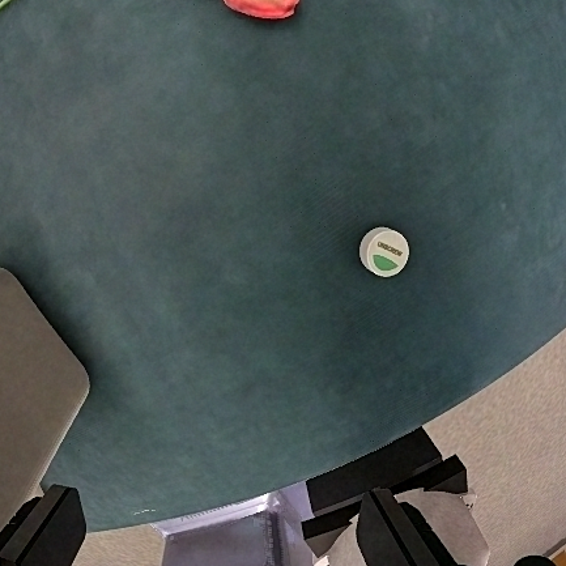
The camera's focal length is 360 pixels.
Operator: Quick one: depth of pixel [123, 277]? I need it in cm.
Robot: The depth is 22.9 cm.
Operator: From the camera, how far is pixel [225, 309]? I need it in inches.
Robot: It's roughly 9.6 in from the lens.
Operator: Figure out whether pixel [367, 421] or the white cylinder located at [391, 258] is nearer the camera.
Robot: Going with the white cylinder located at [391, 258].
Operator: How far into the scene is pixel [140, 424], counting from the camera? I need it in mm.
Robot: Maybe 262 mm.
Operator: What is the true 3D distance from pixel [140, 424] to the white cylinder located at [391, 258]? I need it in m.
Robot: Close to 0.227 m.
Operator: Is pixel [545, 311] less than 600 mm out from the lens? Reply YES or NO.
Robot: YES
